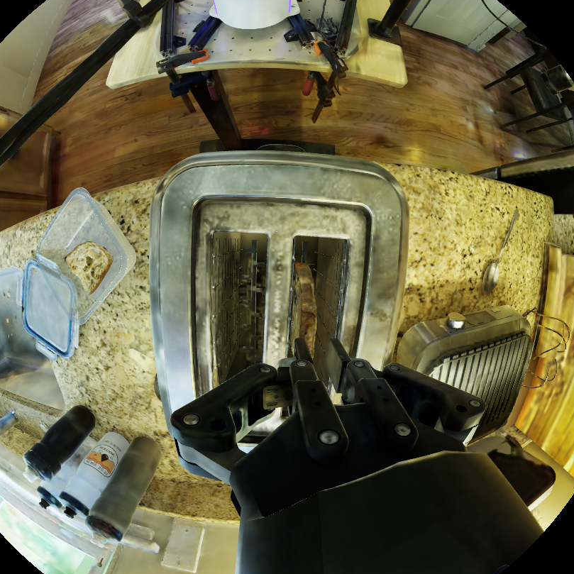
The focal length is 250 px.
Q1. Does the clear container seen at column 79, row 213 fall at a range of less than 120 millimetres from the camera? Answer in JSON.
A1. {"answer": false}

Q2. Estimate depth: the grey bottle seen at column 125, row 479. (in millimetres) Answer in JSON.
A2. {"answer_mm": 279}

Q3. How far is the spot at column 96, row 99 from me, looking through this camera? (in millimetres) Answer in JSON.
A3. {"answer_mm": 993}

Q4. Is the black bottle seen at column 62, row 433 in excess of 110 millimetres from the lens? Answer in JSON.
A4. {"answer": true}

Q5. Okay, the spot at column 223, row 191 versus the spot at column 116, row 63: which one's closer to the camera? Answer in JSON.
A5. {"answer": "spot at column 223, row 191"}

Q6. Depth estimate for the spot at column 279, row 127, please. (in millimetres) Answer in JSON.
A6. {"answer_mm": 1136}

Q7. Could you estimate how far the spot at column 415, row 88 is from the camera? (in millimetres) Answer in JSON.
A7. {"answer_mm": 1104}

